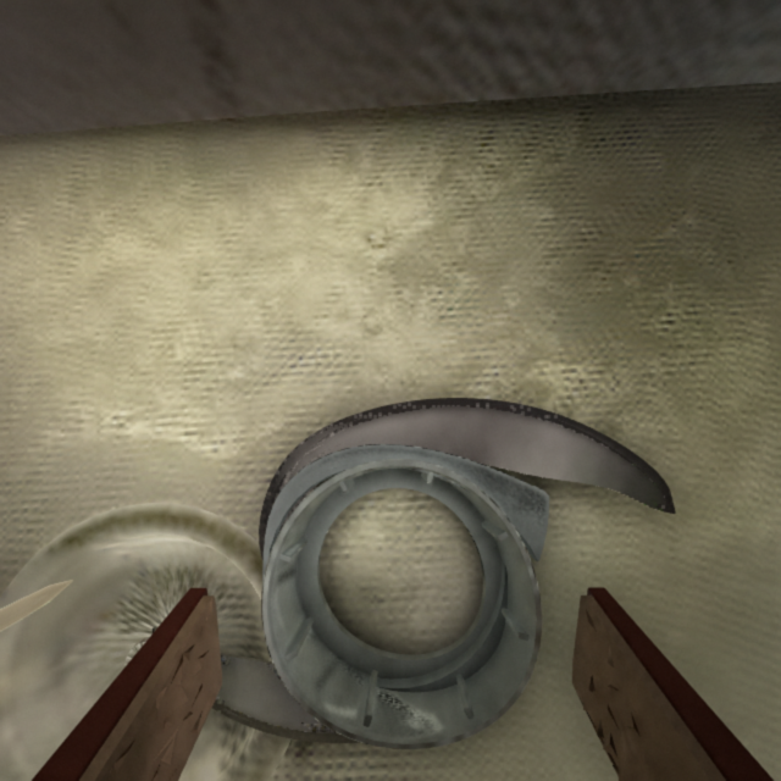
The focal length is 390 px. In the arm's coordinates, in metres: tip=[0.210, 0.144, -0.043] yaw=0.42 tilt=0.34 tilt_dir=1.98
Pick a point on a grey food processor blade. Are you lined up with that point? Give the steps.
Grey food processor blade: at (349, 690)
Going straight down, the gripper lands at: (395, 590)
Gap right in the image ≈ -0.012 m
Gap up in the image ≈ -0.018 m
Image right, in the arm's axes = (cos(yaw), sin(yaw)) = (cos(0.42), sin(0.42)) = (0.913, 0.408)
Image up, in the arm's axes = (-sin(yaw), cos(yaw)) = (-0.408, 0.913)
Move = gap right × image right + gap up × image up = -0.012 × (0.913, 0.408) + (-0.018) × (-0.408, 0.913) = (-0.004, -0.021) m
Target = tip + move = (0.210, 0.144) + (-0.004, -0.021) = (0.206, 0.123) m
Length of the move = √((-0.004)² + (-0.021)²) = 0.021 m
Lined up (within 0.02 m)? 0.021 ≥ 0.02, so no
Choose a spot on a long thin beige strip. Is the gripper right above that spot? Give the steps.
Long thin beige strip: at (18, 613)
Going straight down, the gripper lands at: (395, 590)
Gap right in the image ≈ -0.095 m
Gap up in the image ≈ 0.001 m
Image right, in the arm's axes = (cos(yaw), sin(yaw)) = (cos(0.42), sin(0.42)) = (0.913, 0.408)
Image up, in the arm's axes = (-sin(yaw), cos(yaw)) = (-0.408, 0.913)
Move = gap right × image right + gap up × image up = -0.095 × (0.913, 0.408) + 0.001 × (-0.408, 0.913) = (-0.087, -0.038) m
Target = tip + move = (0.210, 0.144) + (-0.087, -0.038) = (0.123, 0.106) m
Length of the move = √((-0.087)² + (-0.038)²) = 0.095 m
Lined up (within 0.02 m)? 0.095 ≥ 0.02, so no
